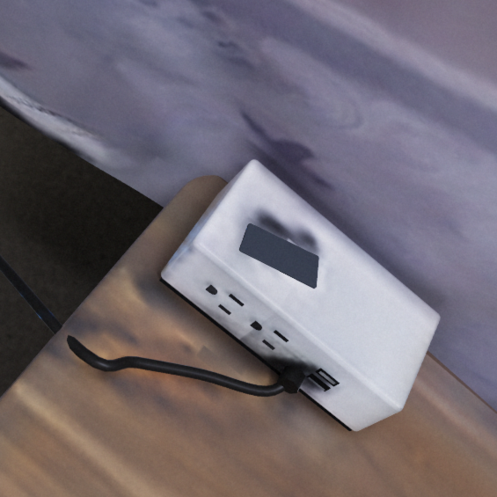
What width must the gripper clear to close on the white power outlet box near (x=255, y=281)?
82 mm
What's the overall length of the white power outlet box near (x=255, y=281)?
141 mm
